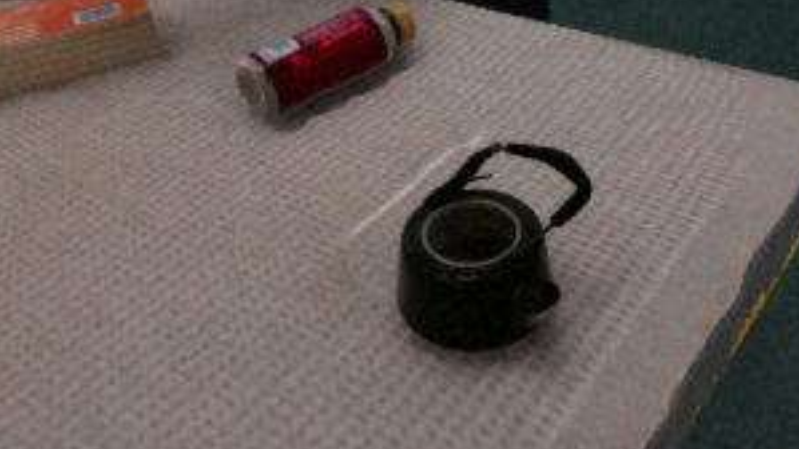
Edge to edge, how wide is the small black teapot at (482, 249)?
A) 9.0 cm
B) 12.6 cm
A
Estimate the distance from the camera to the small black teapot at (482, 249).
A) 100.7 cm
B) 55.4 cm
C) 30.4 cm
B
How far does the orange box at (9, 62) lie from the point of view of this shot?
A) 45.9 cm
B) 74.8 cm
B
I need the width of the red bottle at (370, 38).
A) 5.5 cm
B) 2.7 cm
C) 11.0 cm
A
